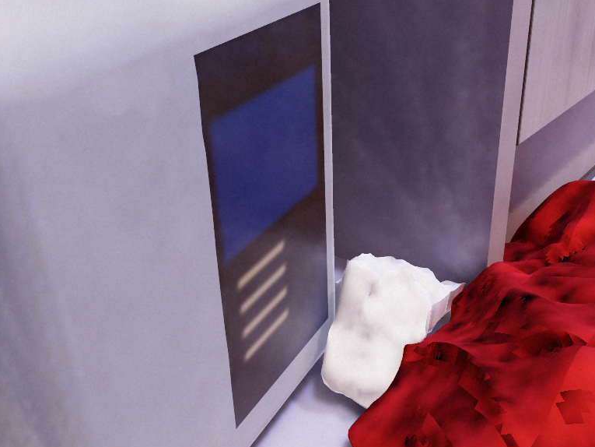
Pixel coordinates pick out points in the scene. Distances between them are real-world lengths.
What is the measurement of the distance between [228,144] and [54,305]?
8.3 cm

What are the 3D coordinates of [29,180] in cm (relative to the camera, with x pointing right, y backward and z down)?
(-6.3, -16.5, -1.0)

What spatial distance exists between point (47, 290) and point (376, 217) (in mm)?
269

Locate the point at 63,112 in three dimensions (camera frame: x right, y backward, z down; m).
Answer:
(-0.057, -0.169, -0.027)

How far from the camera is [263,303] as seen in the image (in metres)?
0.283

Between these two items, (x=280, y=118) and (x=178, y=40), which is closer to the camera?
(x=178, y=40)

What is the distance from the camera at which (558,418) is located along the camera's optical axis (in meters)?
0.242

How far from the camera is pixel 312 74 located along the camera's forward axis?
0.278 m

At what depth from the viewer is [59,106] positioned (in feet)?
0.549

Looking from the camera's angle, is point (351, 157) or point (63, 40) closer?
point (63, 40)

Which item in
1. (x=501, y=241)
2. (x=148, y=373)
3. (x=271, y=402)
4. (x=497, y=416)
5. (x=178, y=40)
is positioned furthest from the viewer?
(x=501, y=241)

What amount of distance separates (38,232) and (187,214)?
5.9 cm

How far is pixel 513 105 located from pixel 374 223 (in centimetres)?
11.8

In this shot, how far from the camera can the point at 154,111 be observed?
7.79 inches

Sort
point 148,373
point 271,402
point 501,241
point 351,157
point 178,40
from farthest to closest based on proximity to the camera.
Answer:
point 351,157, point 501,241, point 271,402, point 148,373, point 178,40

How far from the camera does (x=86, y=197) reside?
182 mm

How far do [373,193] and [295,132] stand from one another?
14.8 cm

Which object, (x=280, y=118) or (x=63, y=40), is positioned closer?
(x=63, y=40)

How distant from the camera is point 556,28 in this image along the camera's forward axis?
357 millimetres

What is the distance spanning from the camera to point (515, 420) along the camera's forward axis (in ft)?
0.798

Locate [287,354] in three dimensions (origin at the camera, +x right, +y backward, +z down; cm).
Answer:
(-0.5, -31.4, 5.9)

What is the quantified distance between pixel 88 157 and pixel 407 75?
0.740 feet

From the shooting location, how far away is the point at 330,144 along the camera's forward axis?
31.0cm
